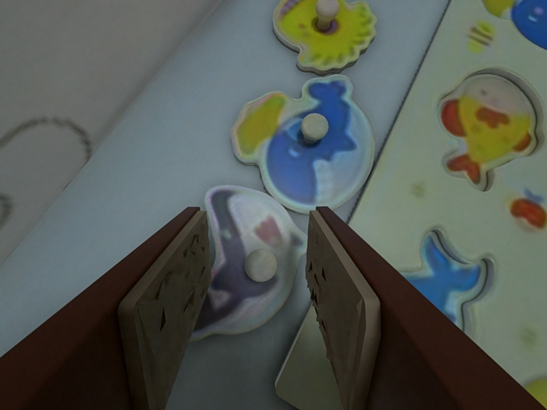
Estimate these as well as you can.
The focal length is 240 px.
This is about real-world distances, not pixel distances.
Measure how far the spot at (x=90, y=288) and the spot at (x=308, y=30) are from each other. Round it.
15 centimetres

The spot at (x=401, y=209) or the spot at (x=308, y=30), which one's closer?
The spot at (x=401, y=209)

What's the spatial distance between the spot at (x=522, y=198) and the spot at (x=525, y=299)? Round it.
4 centimetres

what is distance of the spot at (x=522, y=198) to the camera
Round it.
11 centimetres

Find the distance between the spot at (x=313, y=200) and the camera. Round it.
11 centimetres

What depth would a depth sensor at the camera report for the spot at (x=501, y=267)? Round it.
10 centimetres

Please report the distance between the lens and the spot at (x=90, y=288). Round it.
3 centimetres

